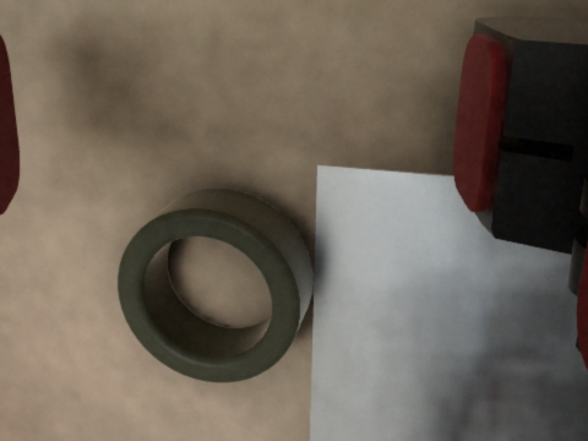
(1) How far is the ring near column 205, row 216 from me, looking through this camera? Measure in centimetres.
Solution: 19.2 centimetres
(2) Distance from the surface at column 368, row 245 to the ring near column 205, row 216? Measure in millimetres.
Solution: 47 millimetres
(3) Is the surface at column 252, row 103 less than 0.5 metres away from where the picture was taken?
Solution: yes
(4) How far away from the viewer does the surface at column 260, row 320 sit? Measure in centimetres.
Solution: 22.5 centimetres
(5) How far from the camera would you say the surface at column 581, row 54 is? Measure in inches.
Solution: 4.9 inches
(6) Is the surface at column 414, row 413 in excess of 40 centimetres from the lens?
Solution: no
